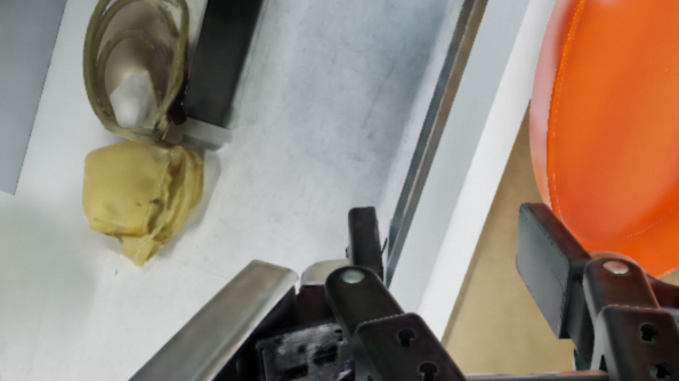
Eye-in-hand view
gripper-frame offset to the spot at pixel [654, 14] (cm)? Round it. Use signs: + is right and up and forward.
(10, 6, 8)
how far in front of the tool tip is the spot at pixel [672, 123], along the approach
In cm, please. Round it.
10
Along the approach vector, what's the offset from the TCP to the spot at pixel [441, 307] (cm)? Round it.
4
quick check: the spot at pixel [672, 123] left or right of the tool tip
right
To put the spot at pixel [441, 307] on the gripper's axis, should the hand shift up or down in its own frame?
down
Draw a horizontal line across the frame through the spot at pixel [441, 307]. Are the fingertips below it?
no
